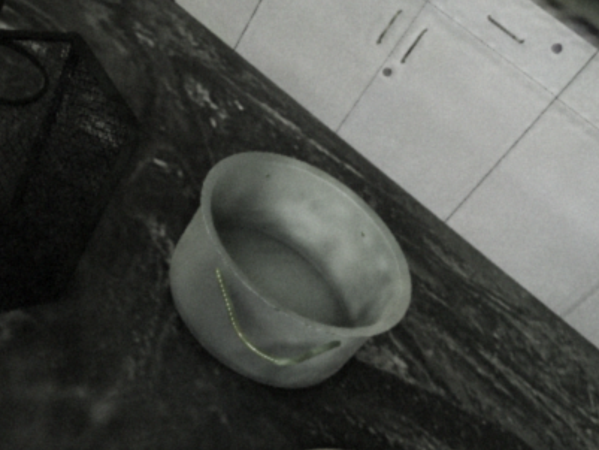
The camera sees the grey pot seen at column 290, row 241 at a depth of 456 mm.
The camera sees pixel column 277, row 289 at a depth of 425 mm.
The range from the camera to pixel column 212, row 239 is 343 mm.
Pixel column 366, row 239 and pixel column 51, row 292 differ in depth, and the closer of them is pixel column 51, row 292.
The distance of pixel column 51, row 292 from the grey pot seen at column 290, row 241 is about 163 mm.
Straight-line distance, pixel column 17, row 358 to pixel column 197, row 102: 252 mm.
